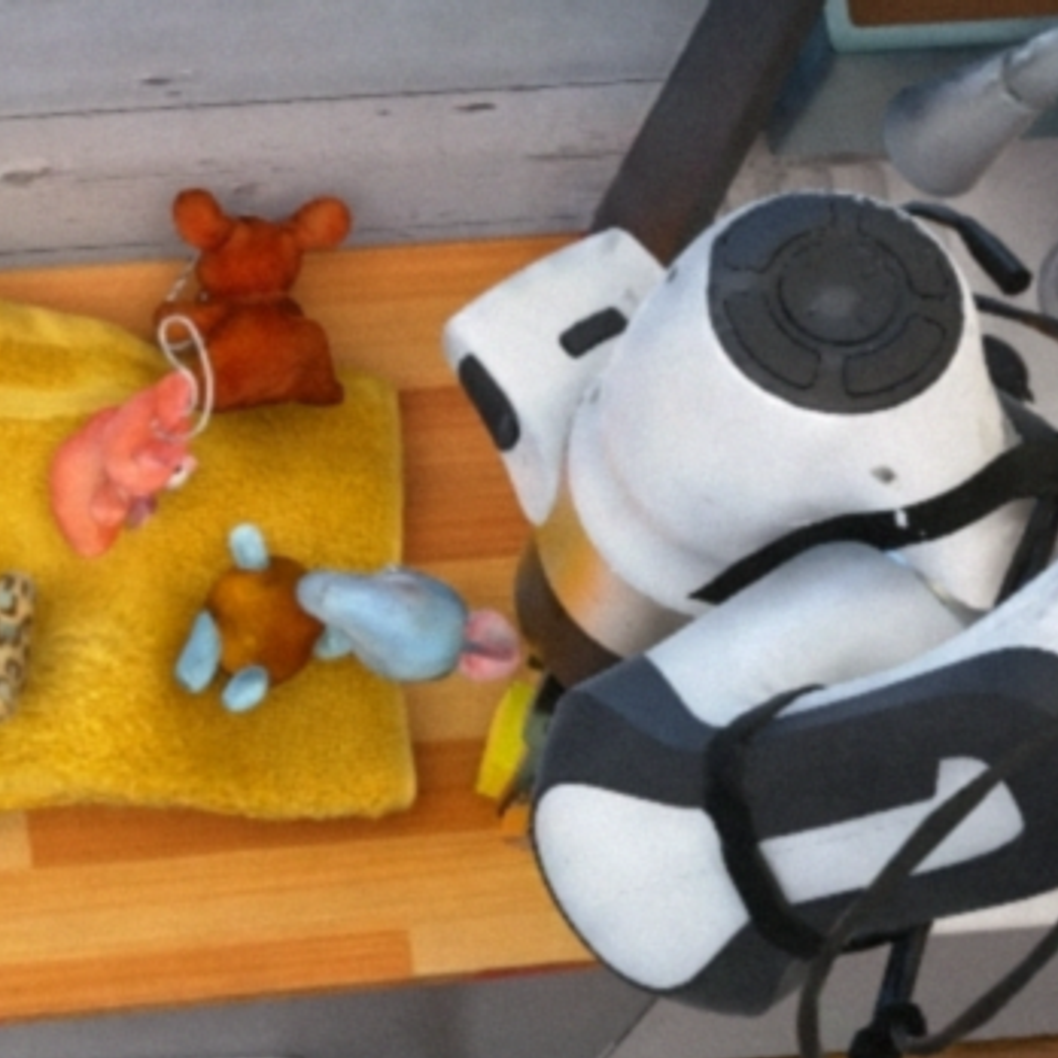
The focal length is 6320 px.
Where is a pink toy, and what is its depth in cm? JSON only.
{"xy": [95, 487], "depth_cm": 198.5}
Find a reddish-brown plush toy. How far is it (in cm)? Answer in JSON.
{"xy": [250, 256], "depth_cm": 202.2}
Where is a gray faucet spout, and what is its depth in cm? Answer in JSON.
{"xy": [940, 144], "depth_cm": 195.1}
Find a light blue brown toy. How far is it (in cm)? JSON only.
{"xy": [369, 612], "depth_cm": 196.1}
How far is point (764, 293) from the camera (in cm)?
166.0
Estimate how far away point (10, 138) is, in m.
1.96
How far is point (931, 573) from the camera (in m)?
1.67
